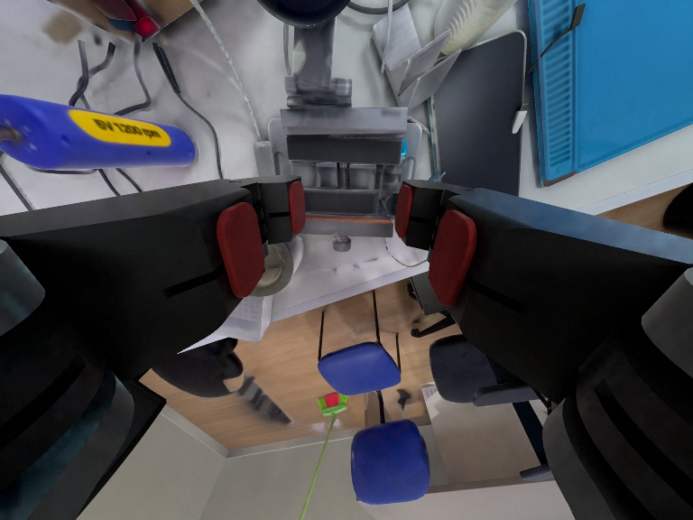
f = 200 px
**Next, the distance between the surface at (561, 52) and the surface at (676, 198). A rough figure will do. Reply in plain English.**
The segment joining the surface at (561, 52) and the surface at (676, 198) has a length of 68 inches.

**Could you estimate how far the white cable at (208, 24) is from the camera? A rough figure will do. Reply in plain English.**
From the lens, the white cable at (208, 24) is about 5 inches away.

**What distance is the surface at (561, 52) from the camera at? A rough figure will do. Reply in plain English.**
The picture puts the surface at (561, 52) at a depth of 7 inches.

